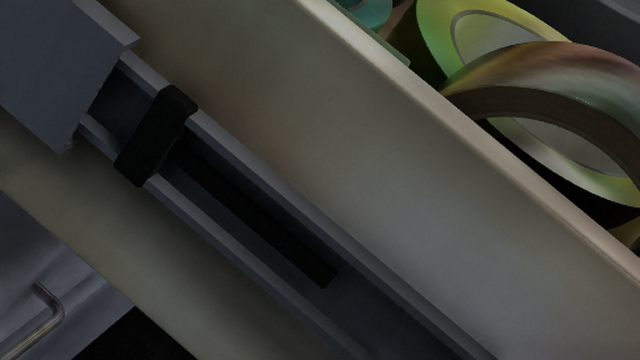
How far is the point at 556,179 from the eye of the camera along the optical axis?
40.1 cm

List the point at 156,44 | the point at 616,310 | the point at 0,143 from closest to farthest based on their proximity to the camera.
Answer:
the point at 616,310 < the point at 156,44 < the point at 0,143

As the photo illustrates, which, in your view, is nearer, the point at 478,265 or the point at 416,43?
the point at 478,265

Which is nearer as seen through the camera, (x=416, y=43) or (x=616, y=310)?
(x=616, y=310)

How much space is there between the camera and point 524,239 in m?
0.31

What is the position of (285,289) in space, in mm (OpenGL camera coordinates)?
(-9, -28, -341)

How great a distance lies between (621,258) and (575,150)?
6.93 inches

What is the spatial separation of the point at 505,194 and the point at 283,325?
73 millimetres

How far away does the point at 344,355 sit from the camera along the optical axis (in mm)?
337

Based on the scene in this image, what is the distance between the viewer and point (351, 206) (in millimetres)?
329

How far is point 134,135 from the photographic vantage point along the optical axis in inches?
13.31

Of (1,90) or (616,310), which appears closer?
(616,310)

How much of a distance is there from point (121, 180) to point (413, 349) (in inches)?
3.50

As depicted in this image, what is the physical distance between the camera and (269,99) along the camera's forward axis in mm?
328

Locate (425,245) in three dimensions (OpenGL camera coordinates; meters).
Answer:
(0.026, -0.016, -0.325)

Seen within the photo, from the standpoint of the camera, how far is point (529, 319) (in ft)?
1.05

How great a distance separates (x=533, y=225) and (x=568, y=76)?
54 mm

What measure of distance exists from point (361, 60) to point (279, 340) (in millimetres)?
82

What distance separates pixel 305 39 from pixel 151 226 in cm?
7.2

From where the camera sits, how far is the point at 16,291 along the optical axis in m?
0.88

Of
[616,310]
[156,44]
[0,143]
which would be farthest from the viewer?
[0,143]

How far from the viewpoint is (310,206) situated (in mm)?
332

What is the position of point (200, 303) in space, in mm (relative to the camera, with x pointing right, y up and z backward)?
(-32, -33, -357)
